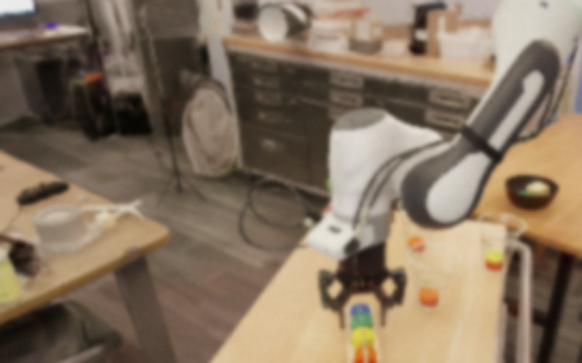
the spot at pixel 486,355 minus the spot at pixel 471,169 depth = 19.7 centimeters
the spot at pixel 304,300 minus the spot at pixel 441,340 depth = 13.9 centimeters
the spot at pixel 523,203 minus the spot at pixel 377,148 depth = 92.7 centimeters
the spray bottle near 3,293 minus the spot at pixel 448,186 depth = 71.5 centimeters
